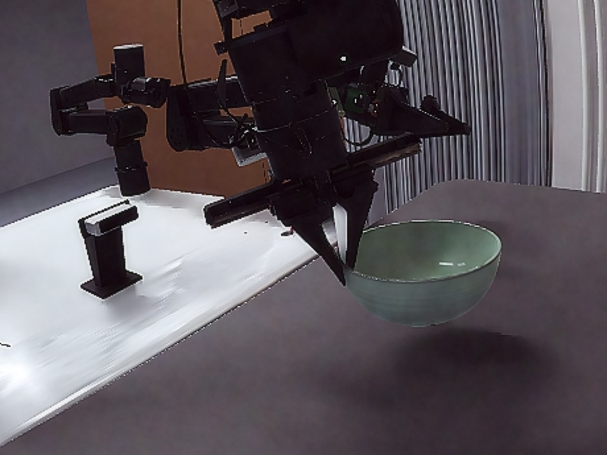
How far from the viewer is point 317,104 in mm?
340

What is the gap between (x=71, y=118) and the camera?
1150 millimetres

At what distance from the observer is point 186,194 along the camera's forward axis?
3.417 feet

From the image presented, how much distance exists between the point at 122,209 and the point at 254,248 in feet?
0.67

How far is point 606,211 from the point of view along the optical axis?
689 millimetres

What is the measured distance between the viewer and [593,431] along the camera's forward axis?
308 millimetres

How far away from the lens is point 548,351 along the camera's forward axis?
408 mm

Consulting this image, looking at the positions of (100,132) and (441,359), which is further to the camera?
(100,132)

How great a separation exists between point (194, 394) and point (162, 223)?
0.51 meters

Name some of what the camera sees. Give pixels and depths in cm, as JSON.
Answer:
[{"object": "green bowl", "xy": [417, 261], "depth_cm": 47.4}]

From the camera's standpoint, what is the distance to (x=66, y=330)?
1.786ft

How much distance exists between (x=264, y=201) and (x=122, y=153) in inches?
30.90

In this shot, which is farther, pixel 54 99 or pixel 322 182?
pixel 54 99

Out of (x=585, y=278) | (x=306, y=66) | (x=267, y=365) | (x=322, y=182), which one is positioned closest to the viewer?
(x=306, y=66)

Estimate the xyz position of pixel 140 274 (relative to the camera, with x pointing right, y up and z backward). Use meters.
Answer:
(-0.220, -0.064, -0.676)

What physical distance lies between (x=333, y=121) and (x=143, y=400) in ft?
0.92

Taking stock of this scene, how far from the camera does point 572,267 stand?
1.792 feet

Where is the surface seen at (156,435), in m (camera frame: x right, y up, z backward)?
(-0.113, -0.163, -0.371)
